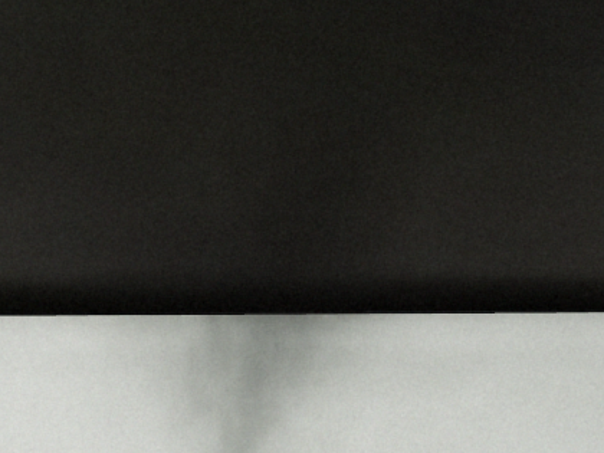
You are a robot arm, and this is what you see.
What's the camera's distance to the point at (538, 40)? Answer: 0.139 meters
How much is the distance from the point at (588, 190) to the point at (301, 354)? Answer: 0.064 meters
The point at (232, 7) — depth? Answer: 0.132 meters
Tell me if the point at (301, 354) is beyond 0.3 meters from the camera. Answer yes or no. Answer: no
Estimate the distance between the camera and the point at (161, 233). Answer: 0.128 meters
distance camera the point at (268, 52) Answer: 0.132 meters
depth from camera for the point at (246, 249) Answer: 0.130 meters
